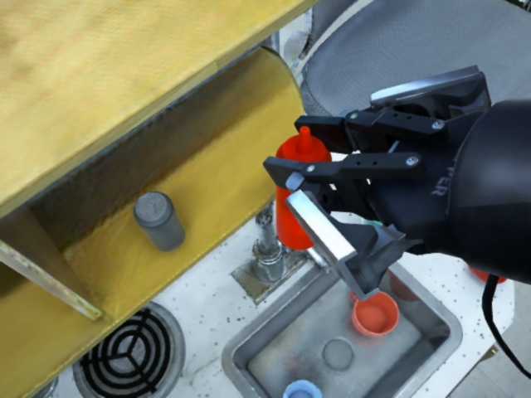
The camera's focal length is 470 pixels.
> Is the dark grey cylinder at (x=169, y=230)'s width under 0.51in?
no
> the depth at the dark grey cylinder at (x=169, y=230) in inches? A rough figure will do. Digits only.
13
